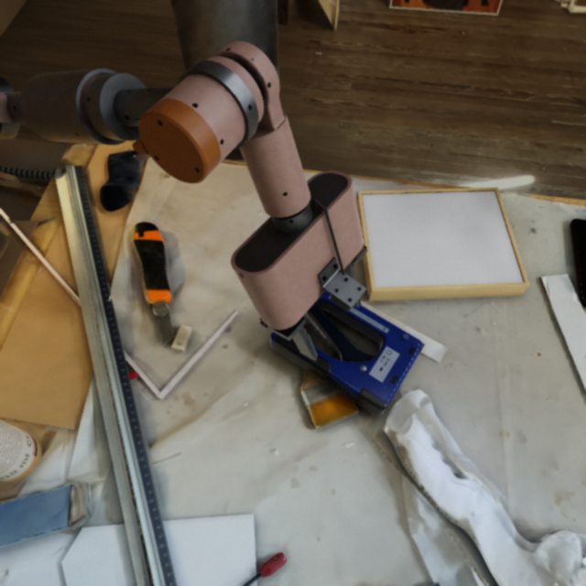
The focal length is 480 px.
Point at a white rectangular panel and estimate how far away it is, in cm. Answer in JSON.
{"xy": [399, 255], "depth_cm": 68.2}
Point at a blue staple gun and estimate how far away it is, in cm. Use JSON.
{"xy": [349, 375], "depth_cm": 58.6}
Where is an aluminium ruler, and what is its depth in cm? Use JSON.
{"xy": [142, 541], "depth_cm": 51.7}
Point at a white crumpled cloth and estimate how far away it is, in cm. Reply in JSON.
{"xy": [428, 446], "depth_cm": 56.3}
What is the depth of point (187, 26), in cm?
69.0
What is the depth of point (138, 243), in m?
0.70
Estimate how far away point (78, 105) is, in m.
0.38
